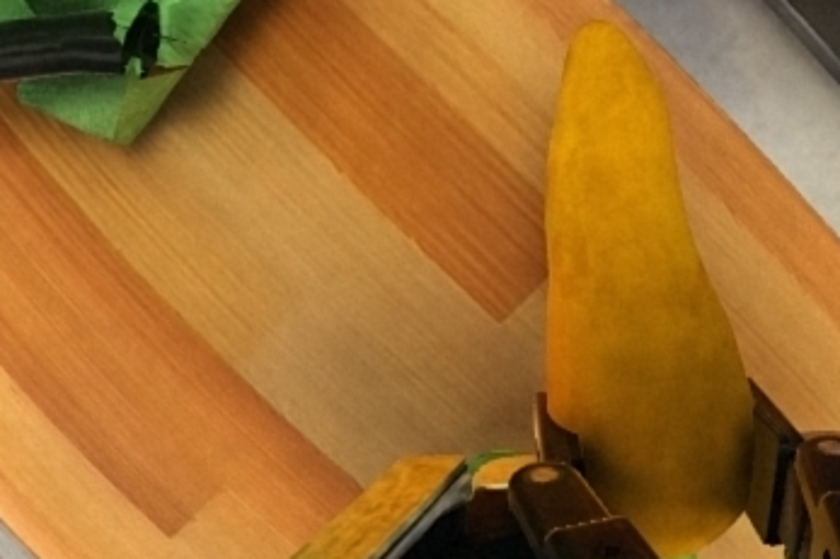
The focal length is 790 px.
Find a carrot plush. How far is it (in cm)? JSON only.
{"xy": [620, 189], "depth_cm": 13.8}
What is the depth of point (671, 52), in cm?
74.3
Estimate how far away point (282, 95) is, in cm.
18.9
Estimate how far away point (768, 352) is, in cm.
19.3
